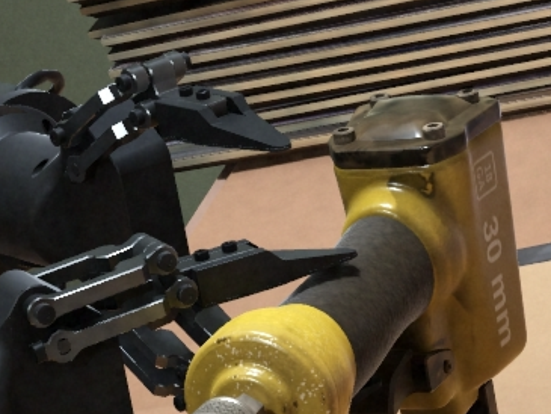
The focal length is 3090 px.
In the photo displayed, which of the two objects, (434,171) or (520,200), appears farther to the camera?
(520,200)

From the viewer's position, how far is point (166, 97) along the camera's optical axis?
3.601 ft

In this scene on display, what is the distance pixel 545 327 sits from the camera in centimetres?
134.6

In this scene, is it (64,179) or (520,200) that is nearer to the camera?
(64,179)

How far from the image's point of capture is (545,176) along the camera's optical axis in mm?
1738

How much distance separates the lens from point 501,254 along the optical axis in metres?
1.113

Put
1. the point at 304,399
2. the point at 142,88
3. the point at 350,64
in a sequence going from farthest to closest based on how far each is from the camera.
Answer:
the point at 350,64, the point at 142,88, the point at 304,399

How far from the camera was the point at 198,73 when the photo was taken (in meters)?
1.887

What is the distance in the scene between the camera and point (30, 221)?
1161 millimetres

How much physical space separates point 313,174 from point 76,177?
2.385 ft

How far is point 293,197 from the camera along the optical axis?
183.6cm

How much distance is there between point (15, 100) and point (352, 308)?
0.245 m

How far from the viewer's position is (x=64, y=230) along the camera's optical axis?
1.161m

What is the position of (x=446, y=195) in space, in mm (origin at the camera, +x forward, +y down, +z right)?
(1079, -4, 60)

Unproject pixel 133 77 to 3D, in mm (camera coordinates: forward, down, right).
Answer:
(1097, -46, -50)

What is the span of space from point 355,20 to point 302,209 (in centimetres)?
12.1

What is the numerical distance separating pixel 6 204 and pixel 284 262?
18.9 cm

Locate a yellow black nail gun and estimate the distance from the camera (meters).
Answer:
(254, 393), 0.965 meters
